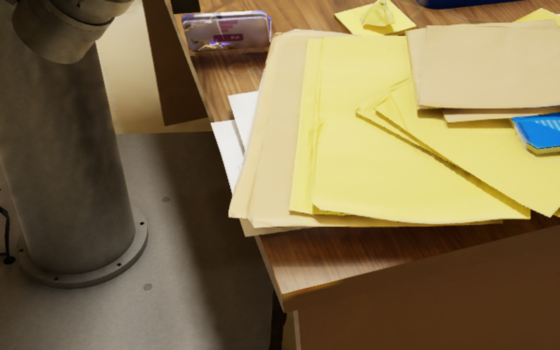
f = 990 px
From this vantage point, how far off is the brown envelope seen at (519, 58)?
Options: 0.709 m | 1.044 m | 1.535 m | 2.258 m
1.044 m
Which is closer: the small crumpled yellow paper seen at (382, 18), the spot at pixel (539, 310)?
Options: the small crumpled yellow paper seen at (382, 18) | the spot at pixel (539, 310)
the spot at pixel (539, 310)
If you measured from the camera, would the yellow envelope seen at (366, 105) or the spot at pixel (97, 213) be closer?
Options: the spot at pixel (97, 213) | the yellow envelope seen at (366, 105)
the yellow envelope seen at (366, 105)
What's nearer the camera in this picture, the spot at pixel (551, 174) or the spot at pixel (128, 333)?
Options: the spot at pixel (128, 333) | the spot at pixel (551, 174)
the spot at pixel (551, 174)
